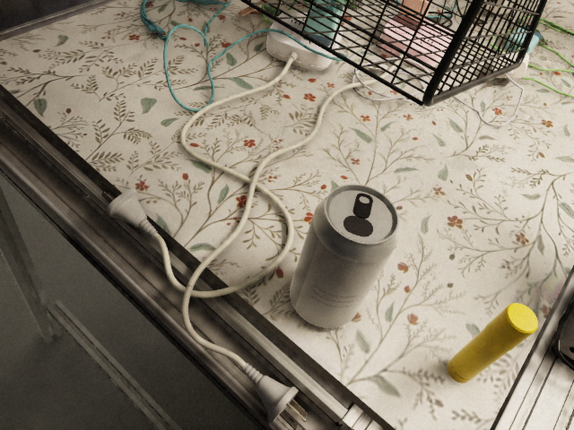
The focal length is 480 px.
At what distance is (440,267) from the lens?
494mm

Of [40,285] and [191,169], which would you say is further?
[40,285]

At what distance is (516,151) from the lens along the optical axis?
0.638 metres

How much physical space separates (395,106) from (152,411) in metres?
0.735

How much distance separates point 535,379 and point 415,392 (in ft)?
0.402

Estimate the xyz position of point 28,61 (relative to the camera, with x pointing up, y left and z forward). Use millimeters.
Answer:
(191, 321, 590)

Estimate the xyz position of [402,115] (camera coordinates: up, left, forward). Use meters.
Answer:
(0.136, -0.157, 0.649)

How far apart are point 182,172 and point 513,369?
381mm

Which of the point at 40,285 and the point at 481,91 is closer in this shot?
the point at 481,91

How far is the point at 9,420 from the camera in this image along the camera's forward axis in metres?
1.017

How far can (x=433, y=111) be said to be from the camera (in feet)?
2.183

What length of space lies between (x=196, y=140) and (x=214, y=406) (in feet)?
2.512

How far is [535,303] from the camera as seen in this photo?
1.592ft

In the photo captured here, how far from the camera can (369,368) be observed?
0.411m

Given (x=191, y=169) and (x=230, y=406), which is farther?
(x=230, y=406)

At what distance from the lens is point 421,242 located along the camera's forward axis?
511 mm

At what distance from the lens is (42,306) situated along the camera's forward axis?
3.422ft
